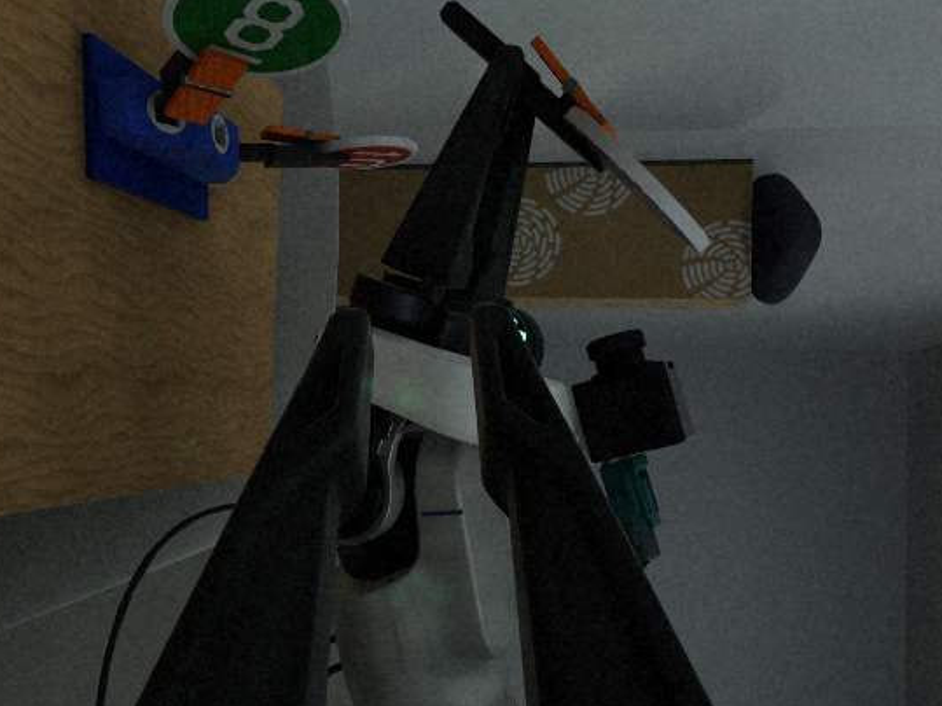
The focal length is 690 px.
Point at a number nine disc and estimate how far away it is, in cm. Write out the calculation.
Location: (640, 177)
Edge pixels: (569, 111), (705, 247)
Span in pixels = √((705 − 569)² + (247 − 111)²) = 192 px
Physical span ≈ 5.9 cm
Depth = focal length × physical span / span in pixels = 690 × 5.9 / 192 = 21.2 cm
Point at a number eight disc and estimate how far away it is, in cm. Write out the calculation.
Location: (226, 0)
Edge pixels: (160, 13), (349, 13)
Span in pixels = 349 − 160 = 189 px
Physical span ≈ 6.0 cm
Depth = focal length × physical span / span in pixels = 690 × 6.0 / 189 = 21.9 cm
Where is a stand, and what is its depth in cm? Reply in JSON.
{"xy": [138, 147], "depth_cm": 29.9}
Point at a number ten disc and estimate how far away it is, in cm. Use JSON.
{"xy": [399, 151], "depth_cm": 38.4}
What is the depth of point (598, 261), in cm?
131.2
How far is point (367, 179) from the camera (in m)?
1.368
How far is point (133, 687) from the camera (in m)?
0.958
